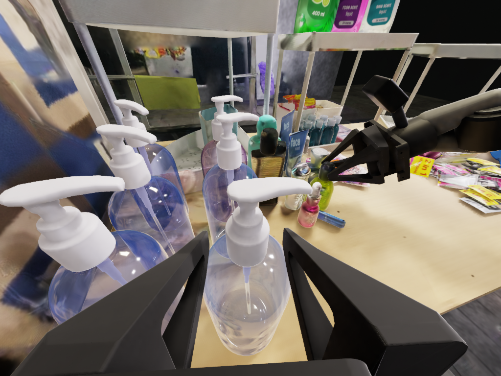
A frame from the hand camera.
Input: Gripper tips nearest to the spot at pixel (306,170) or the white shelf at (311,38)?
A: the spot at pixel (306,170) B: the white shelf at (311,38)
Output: A
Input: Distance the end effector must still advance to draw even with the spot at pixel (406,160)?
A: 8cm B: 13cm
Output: B
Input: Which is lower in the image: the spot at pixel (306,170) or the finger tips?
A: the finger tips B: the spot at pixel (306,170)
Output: A
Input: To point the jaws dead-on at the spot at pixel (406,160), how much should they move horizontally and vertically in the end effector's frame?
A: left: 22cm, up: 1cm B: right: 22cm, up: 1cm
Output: B
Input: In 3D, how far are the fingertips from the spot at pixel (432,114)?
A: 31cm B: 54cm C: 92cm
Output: A
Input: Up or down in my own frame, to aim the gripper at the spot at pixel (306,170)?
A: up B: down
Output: B
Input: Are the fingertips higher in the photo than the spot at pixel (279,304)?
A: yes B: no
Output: A
